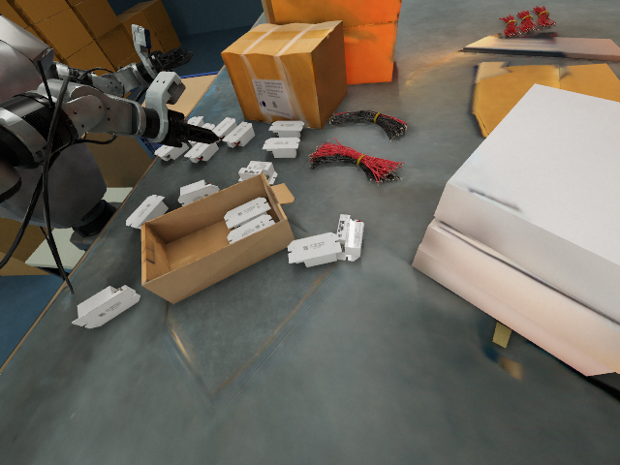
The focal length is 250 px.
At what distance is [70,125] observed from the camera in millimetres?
305

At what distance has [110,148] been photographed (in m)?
1.646

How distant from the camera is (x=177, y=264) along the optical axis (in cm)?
44.3

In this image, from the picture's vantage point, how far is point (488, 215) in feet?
0.786

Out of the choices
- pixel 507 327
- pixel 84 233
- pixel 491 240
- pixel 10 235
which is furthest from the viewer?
pixel 10 235

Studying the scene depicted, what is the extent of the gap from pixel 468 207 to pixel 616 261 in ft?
0.346

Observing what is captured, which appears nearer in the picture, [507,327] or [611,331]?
[611,331]

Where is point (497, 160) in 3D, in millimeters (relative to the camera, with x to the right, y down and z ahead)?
(194, -75, 259)

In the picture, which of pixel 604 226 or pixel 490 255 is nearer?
pixel 604 226

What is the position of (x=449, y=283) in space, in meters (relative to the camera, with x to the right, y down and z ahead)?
(0.190, 0.069, 0.340)

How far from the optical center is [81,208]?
52.0 cm

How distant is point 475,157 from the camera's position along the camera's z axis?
266 millimetres

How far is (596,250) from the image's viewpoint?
0.629ft

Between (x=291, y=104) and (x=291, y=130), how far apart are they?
0.064m

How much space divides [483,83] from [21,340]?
1.075m

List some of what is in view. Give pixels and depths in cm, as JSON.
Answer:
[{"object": "strapped brown carton", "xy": [303, 86], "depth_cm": 55.0}, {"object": "flat box", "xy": [574, 50], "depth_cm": 62.6}, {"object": "small white module", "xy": [89, 312], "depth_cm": 37.2}, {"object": "open brown cardboard box", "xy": [175, 265], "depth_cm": 44.3}, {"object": "white carton", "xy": [552, 300], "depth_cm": 23.1}]

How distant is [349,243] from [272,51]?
45.0 cm

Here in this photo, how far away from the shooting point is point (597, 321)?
211 mm
